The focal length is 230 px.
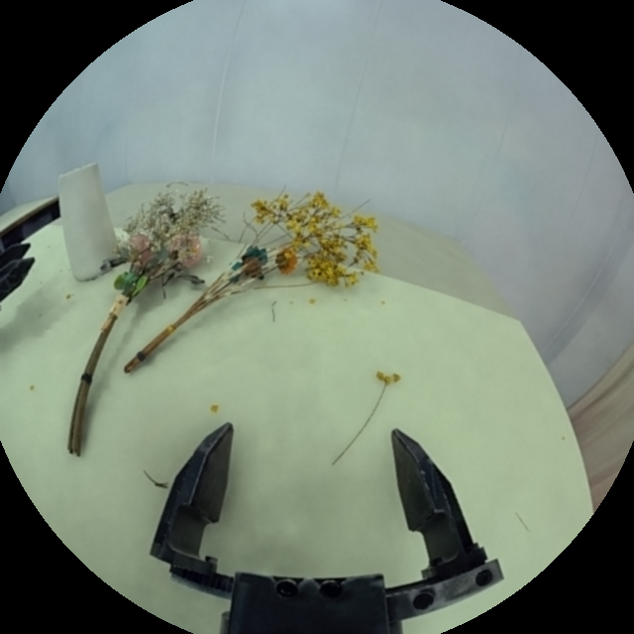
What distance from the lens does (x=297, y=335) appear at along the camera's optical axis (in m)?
0.203

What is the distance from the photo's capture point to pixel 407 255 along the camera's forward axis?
402 mm

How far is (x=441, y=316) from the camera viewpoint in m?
0.272

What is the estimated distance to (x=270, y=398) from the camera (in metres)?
0.153

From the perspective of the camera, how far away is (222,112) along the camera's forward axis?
17.80 inches

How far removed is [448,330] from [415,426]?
0.146 metres

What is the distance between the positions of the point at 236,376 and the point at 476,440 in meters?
0.204

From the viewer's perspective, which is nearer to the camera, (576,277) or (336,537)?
(336,537)

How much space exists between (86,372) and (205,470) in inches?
4.89

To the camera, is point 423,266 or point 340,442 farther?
point 423,266

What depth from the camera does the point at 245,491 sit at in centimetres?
10.3

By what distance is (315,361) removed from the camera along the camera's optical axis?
186mm

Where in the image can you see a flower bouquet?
(286, 266)

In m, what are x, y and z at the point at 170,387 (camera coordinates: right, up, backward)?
(-0.104, -0.050, -0.139)

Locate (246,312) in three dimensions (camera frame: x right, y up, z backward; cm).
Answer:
(-6.6, 0.4, -21.1)

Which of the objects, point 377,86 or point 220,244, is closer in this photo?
point 220,244

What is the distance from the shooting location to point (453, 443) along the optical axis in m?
0.144

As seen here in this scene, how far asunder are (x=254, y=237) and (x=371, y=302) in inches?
8.03
